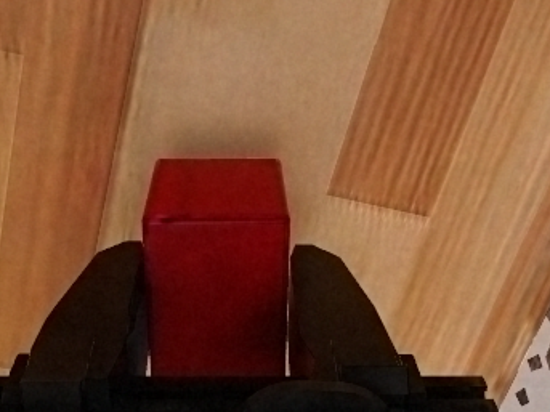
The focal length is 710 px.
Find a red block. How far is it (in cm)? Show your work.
Pixel: (209, 266)
Edge pixels: (144, 266), (288, 266)
Size in the image = 288 - 144 = 144 px
True size ≈ 2.9 cm
Distance from the camera = focal length · true size / size in the image = 710 · 2.9 / 144 = 14.3 cm
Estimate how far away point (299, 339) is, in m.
0.134
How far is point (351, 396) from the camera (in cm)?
11.0
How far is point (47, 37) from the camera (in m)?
0.184
